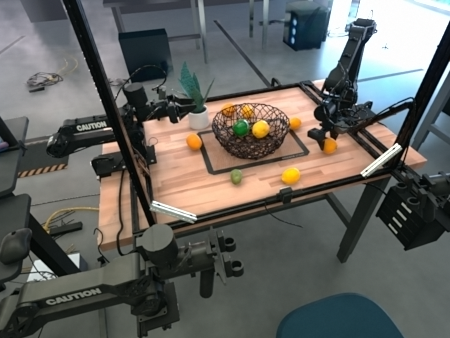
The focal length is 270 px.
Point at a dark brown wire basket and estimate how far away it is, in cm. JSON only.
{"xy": [227, 149], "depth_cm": 104.5}
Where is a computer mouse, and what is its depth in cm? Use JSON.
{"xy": [18, 244], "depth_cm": 67.6}
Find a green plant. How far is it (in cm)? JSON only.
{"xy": [201, 111], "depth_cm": 122.5}
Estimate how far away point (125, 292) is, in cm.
53.2
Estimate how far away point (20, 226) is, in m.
0.756
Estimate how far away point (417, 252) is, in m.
1.719
